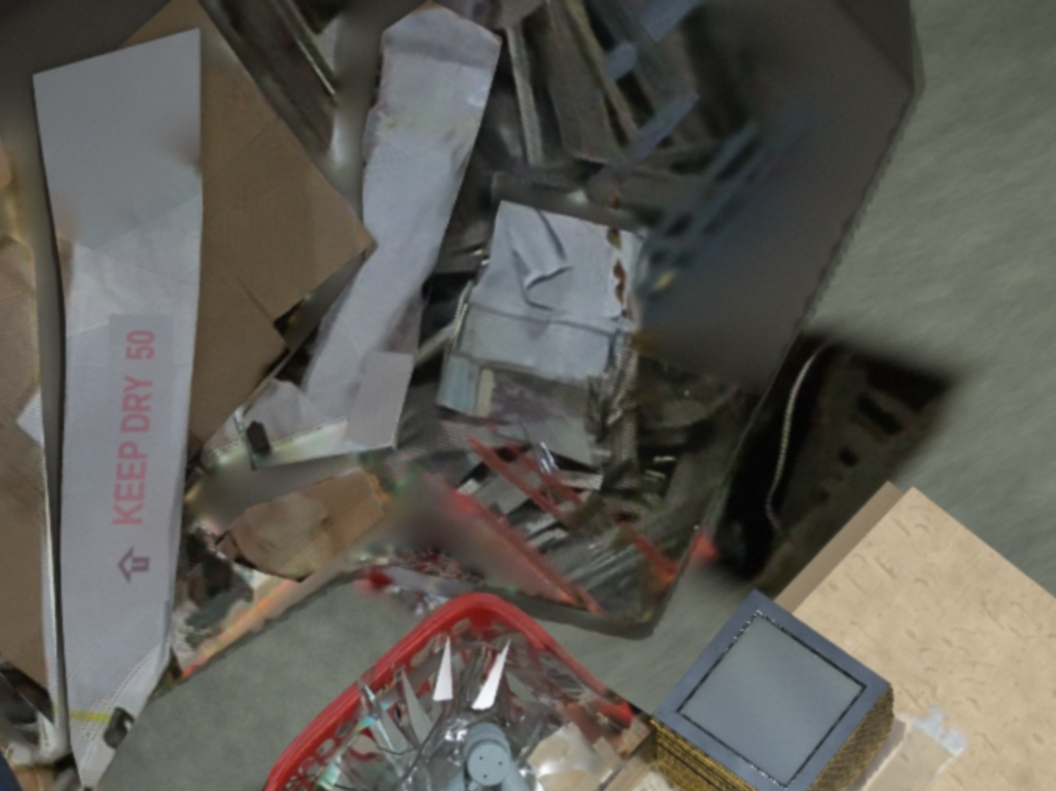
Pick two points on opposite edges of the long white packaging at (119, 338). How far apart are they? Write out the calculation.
Real size ≈ 112.3 cm
Opposite edges: (116, 50), (124, 737)
Size in pixels = √((124 − 116)² + (737 − 50)²) = 687 px
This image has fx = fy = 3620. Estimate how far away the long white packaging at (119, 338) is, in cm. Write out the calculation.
Depth = focal length × real size ÷ size in pixels = 3620 × 112.3 ÷ 687 = 591.7 cm
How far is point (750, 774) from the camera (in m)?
4.385
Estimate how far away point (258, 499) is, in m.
5.558
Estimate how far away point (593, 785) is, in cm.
487.0
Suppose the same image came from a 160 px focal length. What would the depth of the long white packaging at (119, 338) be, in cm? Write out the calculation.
Depth = focal length × real size ÷ size in pixels = 160 × 112.3 ÷ 687 = 26.2 cm
